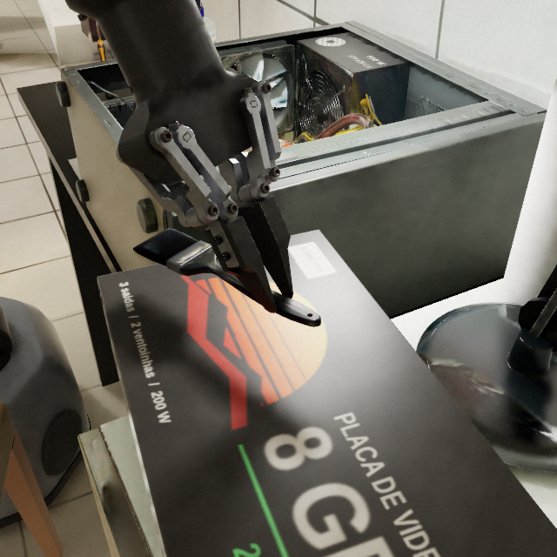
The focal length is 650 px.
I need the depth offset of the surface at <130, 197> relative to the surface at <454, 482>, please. 0.283 m
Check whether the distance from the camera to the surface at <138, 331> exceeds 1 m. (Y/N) N
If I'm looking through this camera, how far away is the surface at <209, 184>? 0.331 m
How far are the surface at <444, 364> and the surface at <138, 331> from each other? 0.219 m
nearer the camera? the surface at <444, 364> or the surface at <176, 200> The surface at <176, 200>
